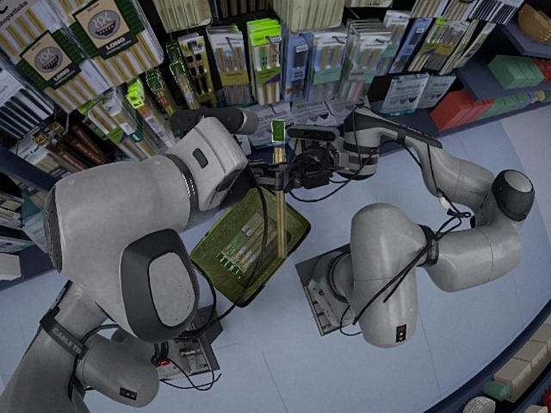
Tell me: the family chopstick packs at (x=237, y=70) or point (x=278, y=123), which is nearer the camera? point (x=278, y=123)
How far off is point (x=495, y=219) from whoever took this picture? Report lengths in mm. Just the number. 384
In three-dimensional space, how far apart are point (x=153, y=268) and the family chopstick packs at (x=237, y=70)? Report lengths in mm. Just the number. 577
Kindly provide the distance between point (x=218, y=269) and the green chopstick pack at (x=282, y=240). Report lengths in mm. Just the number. 691
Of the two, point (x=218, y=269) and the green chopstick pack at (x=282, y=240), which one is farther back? point (x=218, y=269)
